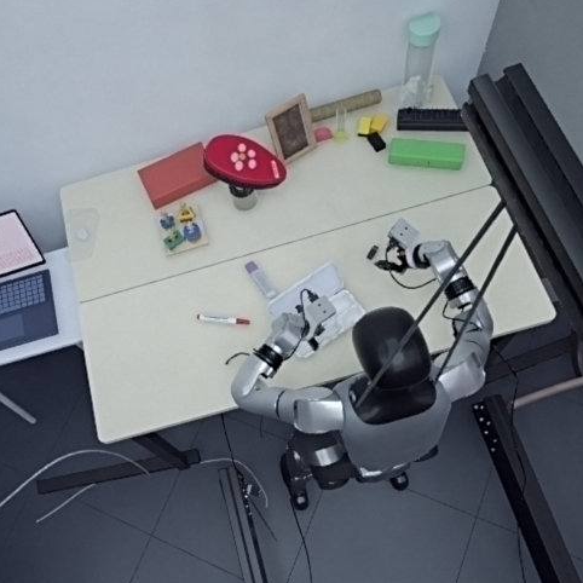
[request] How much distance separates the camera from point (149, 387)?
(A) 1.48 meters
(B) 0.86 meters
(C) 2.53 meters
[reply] A
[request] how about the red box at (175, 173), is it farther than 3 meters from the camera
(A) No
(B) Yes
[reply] A
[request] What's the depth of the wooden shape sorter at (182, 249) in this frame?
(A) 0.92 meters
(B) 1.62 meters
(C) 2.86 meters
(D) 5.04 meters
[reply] B
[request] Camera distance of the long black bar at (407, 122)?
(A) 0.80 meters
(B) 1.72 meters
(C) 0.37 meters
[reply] B
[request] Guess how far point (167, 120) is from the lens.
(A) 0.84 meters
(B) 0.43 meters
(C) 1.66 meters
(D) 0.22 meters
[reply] C
